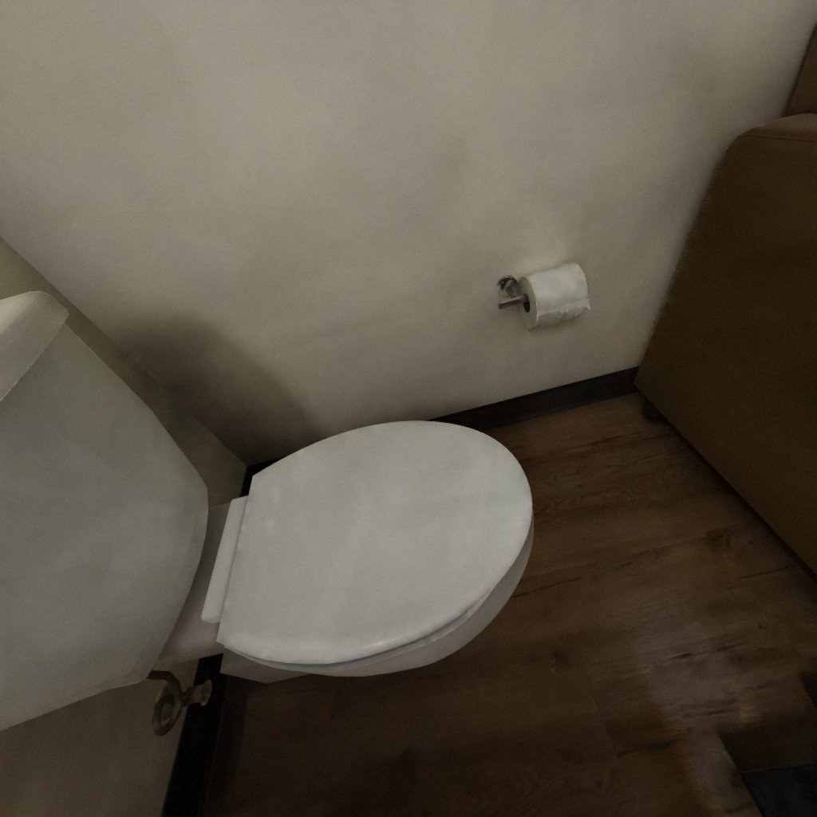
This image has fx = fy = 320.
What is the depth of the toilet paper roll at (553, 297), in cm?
66.3
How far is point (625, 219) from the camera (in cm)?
69.1
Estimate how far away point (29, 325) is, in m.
0.383
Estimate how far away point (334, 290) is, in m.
0.711
